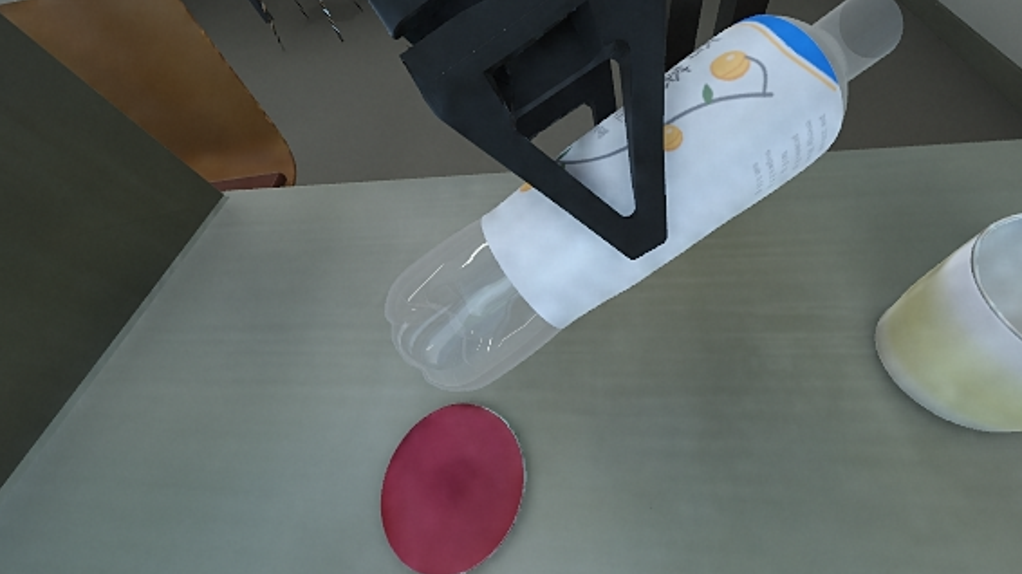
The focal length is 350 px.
(1) How wide is the red round coaster from the gripper's point of view?
Solution: The physical width of the red round coaster comes out to 8.9 cm.
(2) Distance of the iced tea bottle from the lens?
Solution: The estimated depth of the iced tea bottle from the camera is 11.0 cm.
(3) Need depth of the red round coaster from the camera.
Solution: Seen from the camera, the red round coaster lies at a depth of 21.4 cm.
